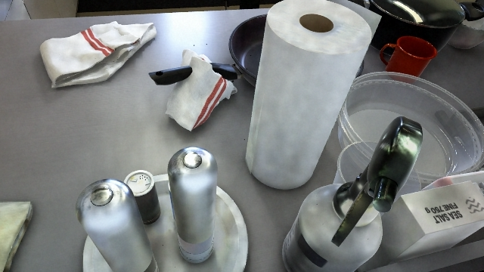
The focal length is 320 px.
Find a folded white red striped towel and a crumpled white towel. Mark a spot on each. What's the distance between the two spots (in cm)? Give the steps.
Folded white red striped towel: pixel (64, 66), depth ≈ 67.7 cm
Crumpled white towel: pixel (199, 97), depth ≈ 61.4 cm
Gap across the image ≈ 30.4 cm
Depth gap = 67.7 - 61.4 = 6.3 cm
Distance = √(gap across the image² + depth gap²) = √(30.4² + 6.3²) = 31.0 cm
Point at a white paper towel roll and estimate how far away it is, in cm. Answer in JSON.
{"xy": [321, 50], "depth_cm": 34.3}
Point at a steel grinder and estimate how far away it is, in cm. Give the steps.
Pixel: (94, 208)
Edges: (90, 238), (142, 221)
Apparent span = √((142 - 90)² + (238 - 221)²) = 55 px
Physical span ≈ 4.9 cm
Distance from the camera = focal length × physical span / apparent span = 320 × 4.9 / 55 = 28.5 cm
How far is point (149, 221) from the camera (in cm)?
48.0
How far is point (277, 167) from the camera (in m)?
0.51
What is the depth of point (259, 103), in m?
0.45
